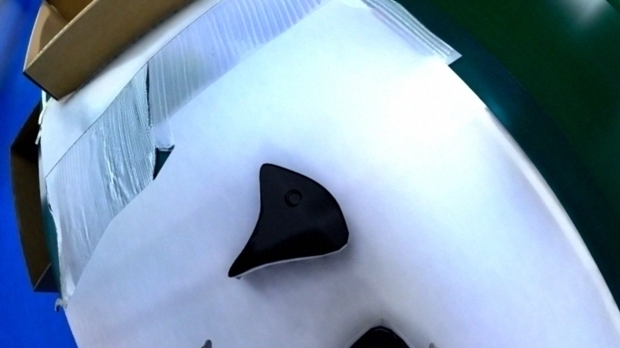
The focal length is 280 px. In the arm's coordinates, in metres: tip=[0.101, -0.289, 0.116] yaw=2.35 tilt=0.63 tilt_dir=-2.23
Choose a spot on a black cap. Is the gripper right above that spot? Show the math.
Black cap: pixel (302, 210)
Where the gripper would land: (331, 314)
Gap right in the picture ≈ -0.012 m
Gap up in the picture ≈ 0.060 m
Picture right, in the arm's axes = (cos(yaw), sin(yaw)) = (cos(2.35), sin(2.35)) = (-0.703, 0.711)
Picture up, in the arm's axes = (-sin(yaw), cos(yaw)) = (-0.711, -0.703)
Move = gap right × picture right + gap up × picture up = -0.012 × (-0.703, 0.711) + 0.060 × (-0.711, -0.703) = (-0.034, -0.051) m
Goal = tip + move = (0.101, -0.289) + (-0.034, -0.051) = (0.067, -0.340) m
Length of the move = √((-0.034)² + (-0.051)²) = 0.061 m
Lined up (within 0.02 m)? 0.061 ≥ 0.02, so no
